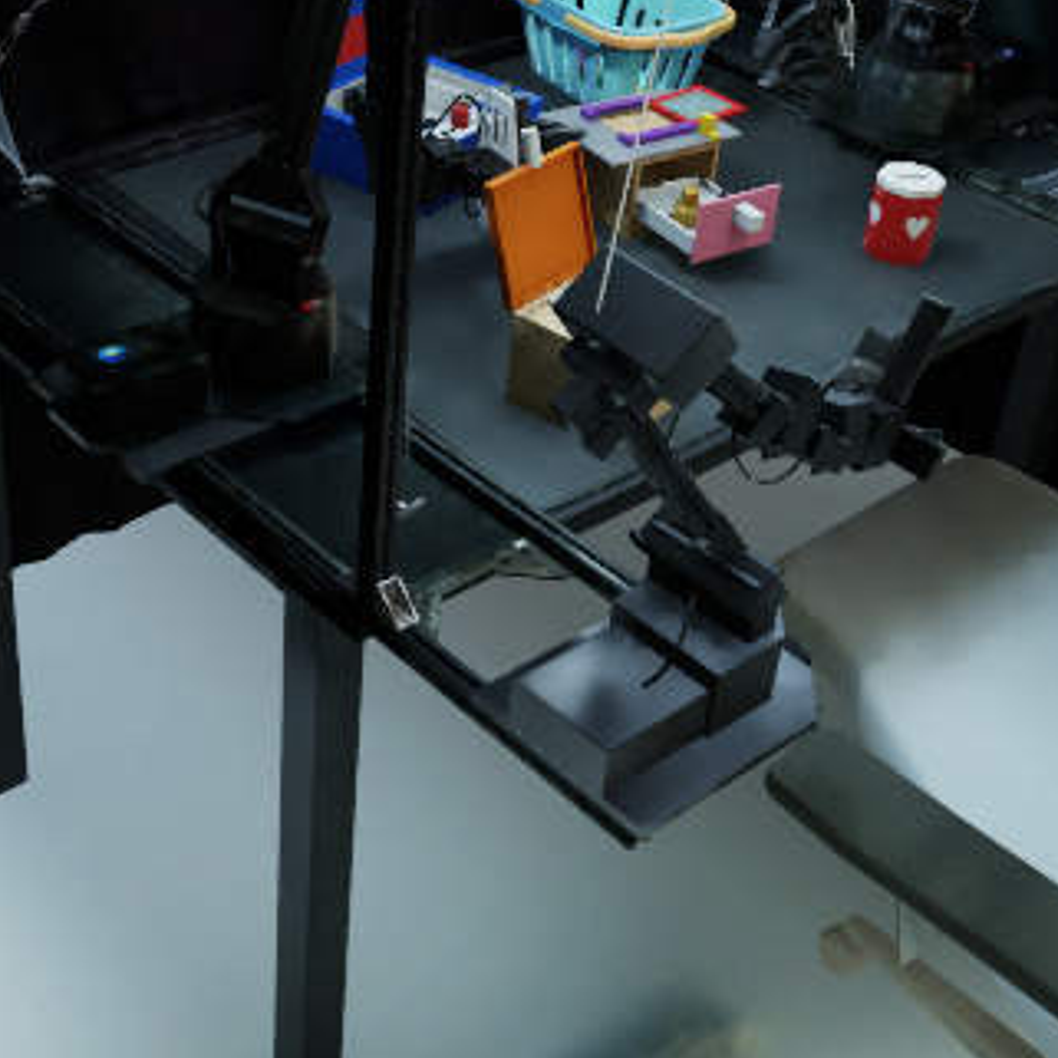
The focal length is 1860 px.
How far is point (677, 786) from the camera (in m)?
1.239
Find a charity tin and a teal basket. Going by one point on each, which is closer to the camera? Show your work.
Charity tin: at (908, 212), depth ≈ 189.4 cm
Teal basket: at (621, 64), depth ≈ 211.2 cm
Comparison: 189.4 < 211.2
Closer to the camera: charity tin
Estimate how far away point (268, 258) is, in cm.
158.1
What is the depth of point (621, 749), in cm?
121.2
